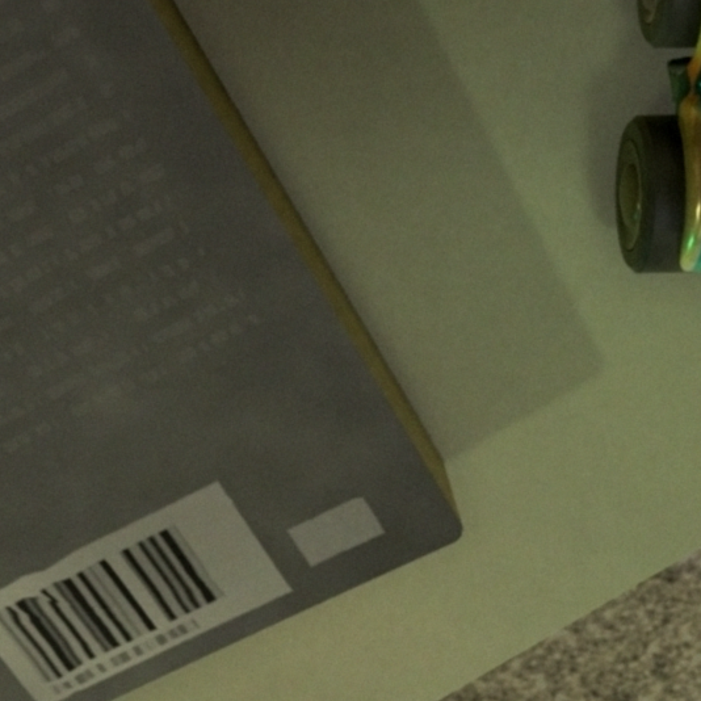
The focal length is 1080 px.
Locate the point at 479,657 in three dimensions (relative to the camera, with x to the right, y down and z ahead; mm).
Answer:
(30, 71, 250)

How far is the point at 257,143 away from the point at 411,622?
11.4 cm

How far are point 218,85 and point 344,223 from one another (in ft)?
0.119

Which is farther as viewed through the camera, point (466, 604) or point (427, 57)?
point (466, 604)

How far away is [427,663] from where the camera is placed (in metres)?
0.251

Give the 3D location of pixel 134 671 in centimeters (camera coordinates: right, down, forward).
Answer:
(-4.3, 6.4, 21.7)

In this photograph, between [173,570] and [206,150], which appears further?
[173,570]

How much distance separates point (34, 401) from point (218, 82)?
0.068 metres

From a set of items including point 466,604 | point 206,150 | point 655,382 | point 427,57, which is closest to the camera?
point 206,150

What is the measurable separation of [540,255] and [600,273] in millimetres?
13

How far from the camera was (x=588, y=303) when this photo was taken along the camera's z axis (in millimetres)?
219

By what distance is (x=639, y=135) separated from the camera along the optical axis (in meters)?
0.187

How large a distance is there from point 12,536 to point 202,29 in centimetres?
10.2

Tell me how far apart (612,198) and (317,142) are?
0.060 meters

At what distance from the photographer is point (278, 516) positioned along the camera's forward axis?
0.664ft

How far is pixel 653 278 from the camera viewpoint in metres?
0.217

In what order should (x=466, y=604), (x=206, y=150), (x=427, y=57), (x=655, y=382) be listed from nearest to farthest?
(x=206, y=150)
(x=427, y=57)
(x=655, y=382)
(x=466, y=604)

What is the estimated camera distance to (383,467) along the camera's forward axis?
197 mm

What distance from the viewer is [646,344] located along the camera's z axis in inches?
8.73

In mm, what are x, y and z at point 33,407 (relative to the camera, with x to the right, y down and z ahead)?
(-57, 10, 197)

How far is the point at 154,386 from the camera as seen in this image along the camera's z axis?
0.637ft

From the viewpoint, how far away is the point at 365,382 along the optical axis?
191 mm

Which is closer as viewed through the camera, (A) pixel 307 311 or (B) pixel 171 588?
(A) pixel 307 311
